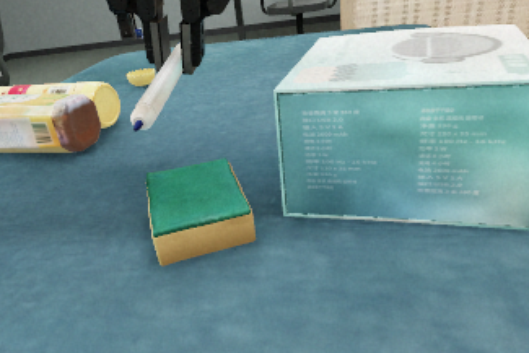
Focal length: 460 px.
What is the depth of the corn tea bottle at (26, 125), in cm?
51.6
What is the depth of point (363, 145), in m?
0.288
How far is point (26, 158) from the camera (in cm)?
51.2
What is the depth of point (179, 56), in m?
0.338
